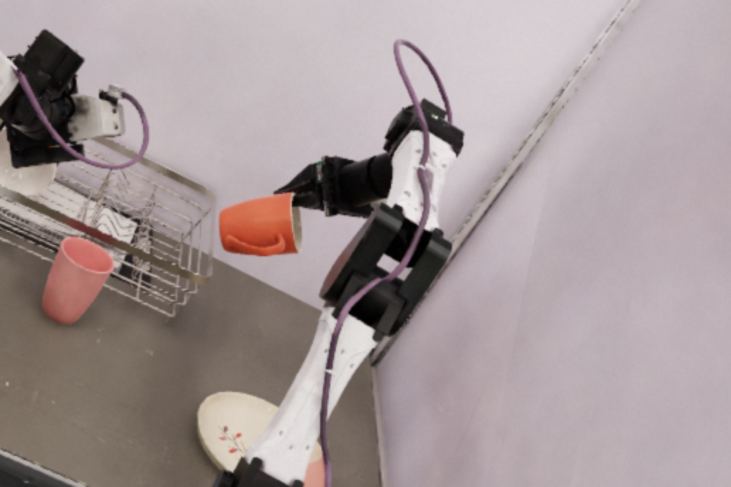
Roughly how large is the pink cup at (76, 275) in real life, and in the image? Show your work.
Physical span ~ 12.2 cm
Edge pixels: (54, 321), (93, 243)
Apparent span = sqrt((93 - 54)**2 + (321 - 243)**2) = 87 px
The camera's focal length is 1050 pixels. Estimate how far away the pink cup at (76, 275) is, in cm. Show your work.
Depth = focal length * physical span / apparent span = 1050 * 12.2 / 87 = 147.2 cm
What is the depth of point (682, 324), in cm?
112.4
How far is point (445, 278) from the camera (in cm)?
180.5
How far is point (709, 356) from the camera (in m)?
1.06
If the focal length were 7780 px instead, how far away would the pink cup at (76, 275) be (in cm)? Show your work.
Depth = focal length * physical span / apparent span = 7780 * 12.2 / 87 = 1091.0 cm
